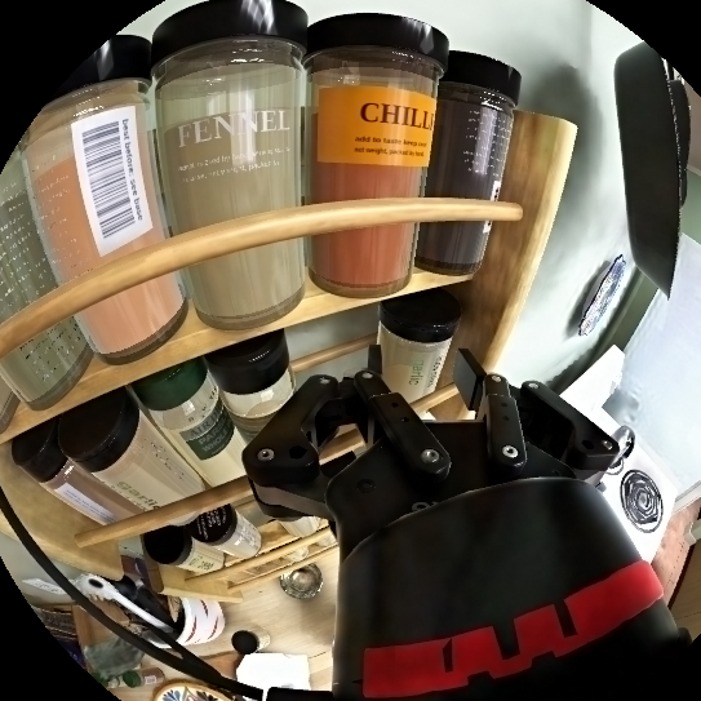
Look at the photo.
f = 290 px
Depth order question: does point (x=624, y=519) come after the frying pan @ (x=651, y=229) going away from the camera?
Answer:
Yes
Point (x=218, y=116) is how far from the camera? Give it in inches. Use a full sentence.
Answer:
Along the camera's viewing axis, point (x=218, y=116) is 2.0 inches out.
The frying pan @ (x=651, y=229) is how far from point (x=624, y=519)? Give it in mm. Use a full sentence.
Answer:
Measured in 3D, the distance from point (x=624, y=519) to the frying pan @ (x=651, y=229) is 919 millimetres.
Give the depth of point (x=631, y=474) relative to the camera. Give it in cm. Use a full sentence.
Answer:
The estimated depth of point (x=631, y=474) from the camera is 58.0 centimetres.
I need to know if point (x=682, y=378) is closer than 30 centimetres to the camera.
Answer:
No
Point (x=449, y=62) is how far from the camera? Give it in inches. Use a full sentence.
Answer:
The depth of point (x=449, y=62) is 2.6 inches.
